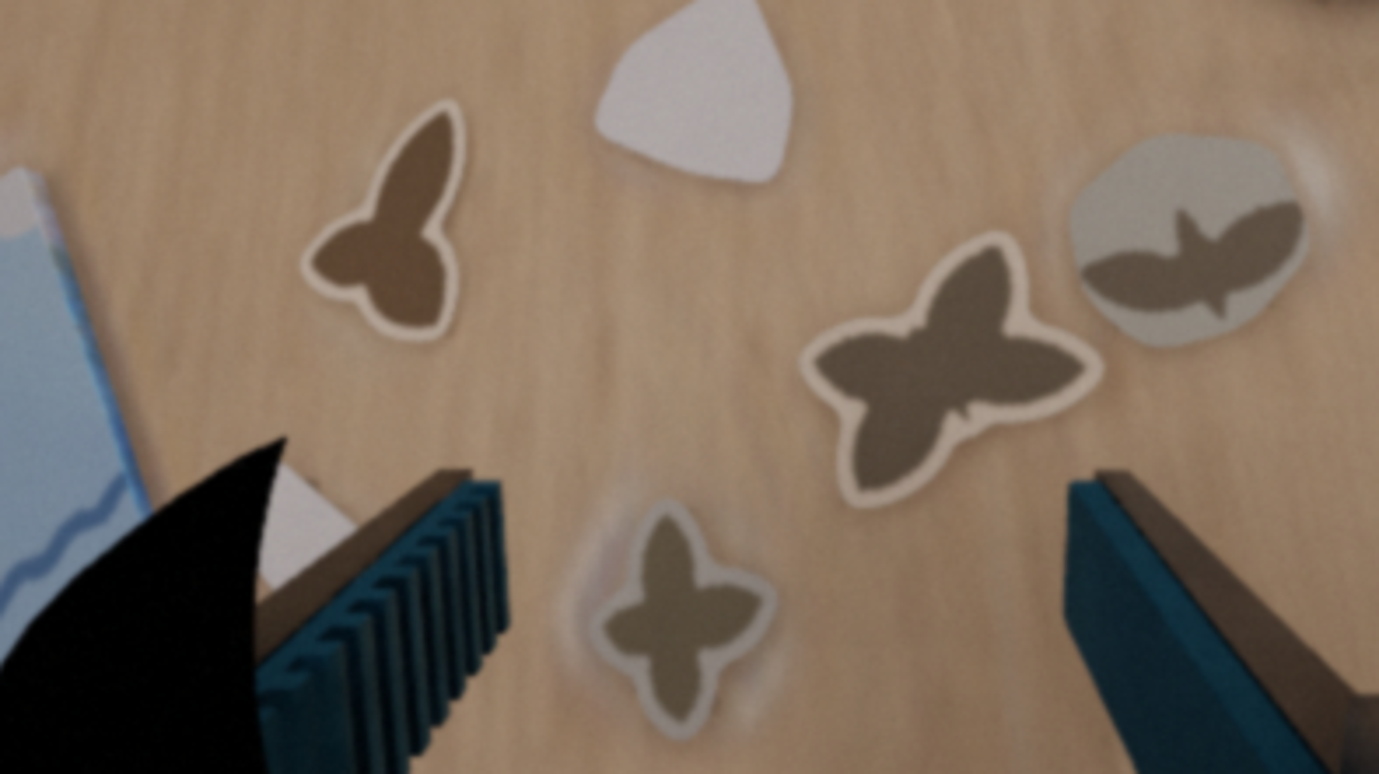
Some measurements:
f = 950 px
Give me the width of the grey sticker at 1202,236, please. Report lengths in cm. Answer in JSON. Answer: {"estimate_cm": 5.4}
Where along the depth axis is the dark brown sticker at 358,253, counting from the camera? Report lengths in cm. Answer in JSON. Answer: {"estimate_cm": 28.6}
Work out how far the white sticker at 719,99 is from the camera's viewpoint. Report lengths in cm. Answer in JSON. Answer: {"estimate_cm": 27.0}
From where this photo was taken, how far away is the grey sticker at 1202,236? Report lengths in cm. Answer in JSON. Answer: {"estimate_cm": 22.6}
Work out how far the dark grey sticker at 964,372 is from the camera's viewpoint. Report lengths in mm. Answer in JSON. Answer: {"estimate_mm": 231}
